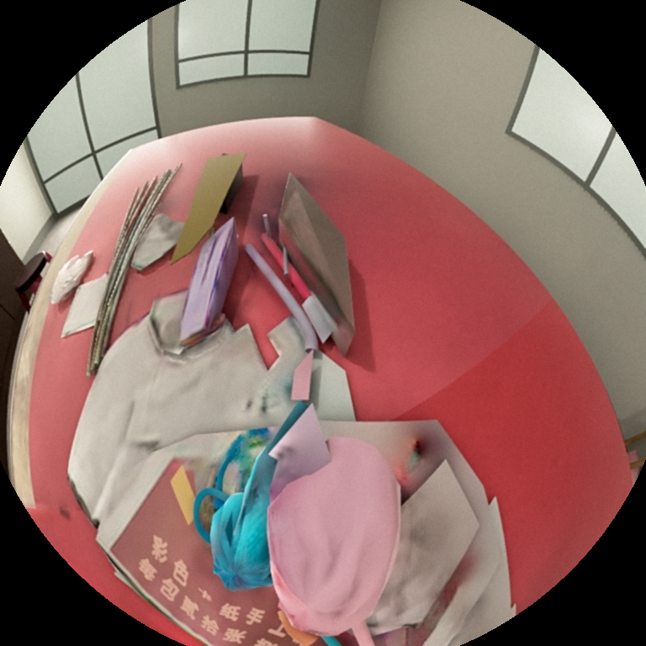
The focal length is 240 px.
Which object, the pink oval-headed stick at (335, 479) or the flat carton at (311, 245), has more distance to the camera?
The flat carton
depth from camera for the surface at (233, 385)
23.4 cm
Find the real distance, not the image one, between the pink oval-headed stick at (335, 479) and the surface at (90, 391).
31.2 cm
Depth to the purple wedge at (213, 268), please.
27.5 cm
